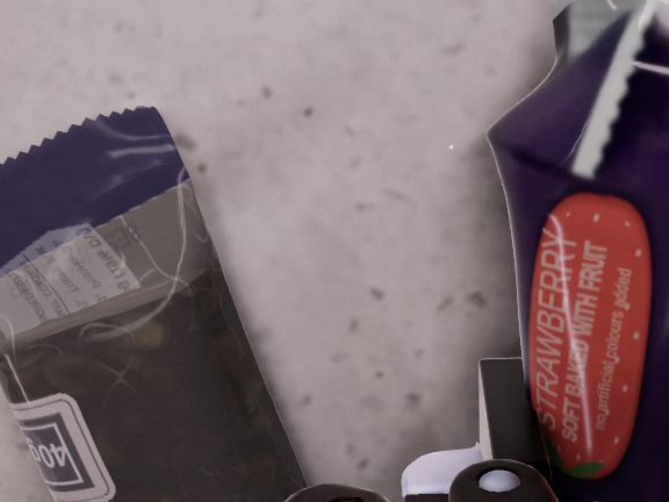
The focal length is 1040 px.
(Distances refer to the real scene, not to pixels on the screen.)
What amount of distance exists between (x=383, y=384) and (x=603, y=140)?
5.8 cm

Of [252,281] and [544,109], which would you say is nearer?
[544,109]

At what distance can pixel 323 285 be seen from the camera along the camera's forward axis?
0.165 meters

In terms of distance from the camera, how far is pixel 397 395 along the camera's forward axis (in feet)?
0.556

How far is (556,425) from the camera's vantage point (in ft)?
0.459

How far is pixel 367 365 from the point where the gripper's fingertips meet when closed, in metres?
0.042

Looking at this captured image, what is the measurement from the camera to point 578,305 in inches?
5.32

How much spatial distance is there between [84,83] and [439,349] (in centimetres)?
6.9

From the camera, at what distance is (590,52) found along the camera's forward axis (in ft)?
0.440

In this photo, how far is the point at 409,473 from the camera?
5.32 inches

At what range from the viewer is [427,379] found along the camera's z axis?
168mm

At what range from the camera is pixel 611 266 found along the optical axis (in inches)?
5.20

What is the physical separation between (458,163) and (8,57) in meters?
0.070

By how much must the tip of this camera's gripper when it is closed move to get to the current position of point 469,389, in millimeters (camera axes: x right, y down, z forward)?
(-24, -3, 2)

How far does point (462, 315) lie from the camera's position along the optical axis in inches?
6.49

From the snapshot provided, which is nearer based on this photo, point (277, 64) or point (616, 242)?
point (616, 242)

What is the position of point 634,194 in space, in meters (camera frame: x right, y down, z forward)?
(0.038, -0.007, 0.130)

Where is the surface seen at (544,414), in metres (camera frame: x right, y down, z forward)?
(0.029, 0.023, 0.142)

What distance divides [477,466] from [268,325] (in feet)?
0.176

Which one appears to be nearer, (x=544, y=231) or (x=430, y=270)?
(x=544, y=231)

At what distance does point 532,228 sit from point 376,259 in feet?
0.106

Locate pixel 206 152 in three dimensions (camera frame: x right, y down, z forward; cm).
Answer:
(-2.0, -1.5, 16.1)
